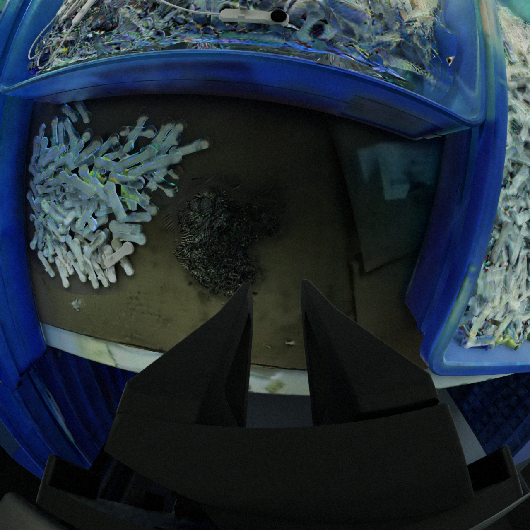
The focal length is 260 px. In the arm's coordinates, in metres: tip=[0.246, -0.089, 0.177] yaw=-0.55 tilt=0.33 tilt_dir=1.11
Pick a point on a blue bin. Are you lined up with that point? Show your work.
Blue bin: at (469, 155)
Going straight down, the gripper lands at: (279, 242)
Error right in the image ≈ 0.145 m
Error up in the image ≈ 0.079 m
Image right, in the arm's axes = (cos(yaw), sin(yaw)) = (cos(-0.55), sin(-0.55)) = (0.853, -0.523)
Image up, in the arm's axes = (-sin(yaw), cos(yaw)) = (0.523, 0.853)
Move = error right × image right + error up × image up = 0.145 × (0.853, -0.523) + 0.079 × (0.523, 0.853) = (0.165, -0.008) m
New position = tip + move = (0.246, -0.089) + (0.165, -0.008) = (0.411, -0.097) m
Distance to move = √(0.165² + (-0.008)²) = 0.165 m
Lined up (within 0.02 m)? 0.165 ≥ 0.02, so no
